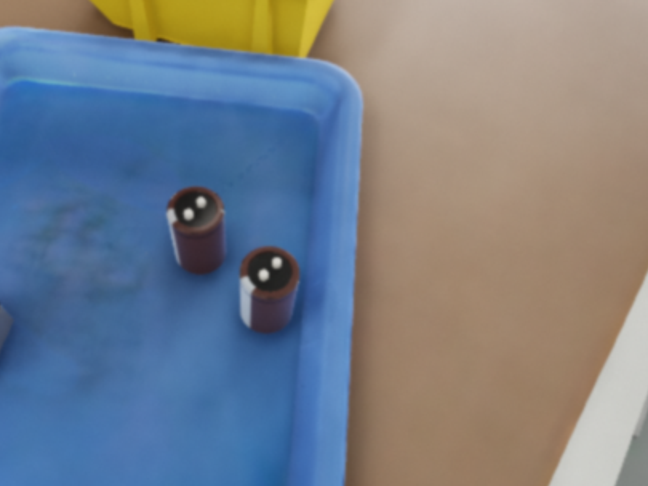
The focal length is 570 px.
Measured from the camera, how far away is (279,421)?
0.288 metres

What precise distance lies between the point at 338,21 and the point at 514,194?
7.41 inches

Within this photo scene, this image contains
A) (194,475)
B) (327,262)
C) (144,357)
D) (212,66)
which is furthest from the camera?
(212,66)

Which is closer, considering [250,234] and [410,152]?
[250,234]

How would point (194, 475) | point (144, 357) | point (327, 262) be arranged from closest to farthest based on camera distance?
point (194, 475)
point (144, 357)
point (327, 262)

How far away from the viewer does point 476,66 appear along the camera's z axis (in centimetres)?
44.2

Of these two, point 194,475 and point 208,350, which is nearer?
point 194,475

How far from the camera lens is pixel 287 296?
27.6cm

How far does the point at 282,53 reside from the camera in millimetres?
399

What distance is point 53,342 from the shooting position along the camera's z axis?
0.960 ft

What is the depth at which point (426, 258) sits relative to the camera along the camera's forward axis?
1.160 ft

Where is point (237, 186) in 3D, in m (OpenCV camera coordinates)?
(-0.055, -0.035, 0.359)

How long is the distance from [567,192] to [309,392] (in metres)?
0.223

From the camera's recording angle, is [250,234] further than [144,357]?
Yes

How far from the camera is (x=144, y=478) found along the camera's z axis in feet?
0.869

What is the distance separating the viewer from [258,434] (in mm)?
283

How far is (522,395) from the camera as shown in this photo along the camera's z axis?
0.318m

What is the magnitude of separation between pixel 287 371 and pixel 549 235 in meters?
0.189

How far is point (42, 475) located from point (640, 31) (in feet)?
1.703

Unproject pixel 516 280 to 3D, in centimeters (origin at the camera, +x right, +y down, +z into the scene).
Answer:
(11.3, 2.3, 35.4)

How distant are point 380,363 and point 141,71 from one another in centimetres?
24.8

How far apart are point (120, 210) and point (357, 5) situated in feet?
0.828

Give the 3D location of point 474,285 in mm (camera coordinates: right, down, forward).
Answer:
(88, 26, 348)
